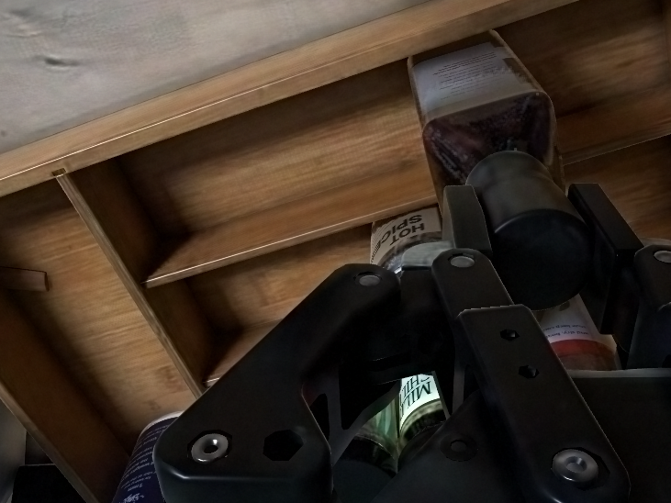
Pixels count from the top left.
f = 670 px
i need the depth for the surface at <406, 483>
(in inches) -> about 3.4 in
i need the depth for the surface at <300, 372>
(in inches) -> about 4.1 in
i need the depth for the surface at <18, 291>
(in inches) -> about 14.4 in
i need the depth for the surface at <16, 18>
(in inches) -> about 12.0 in
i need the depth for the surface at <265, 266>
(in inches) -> about 13.8 in
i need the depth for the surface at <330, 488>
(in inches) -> about 3.6 in
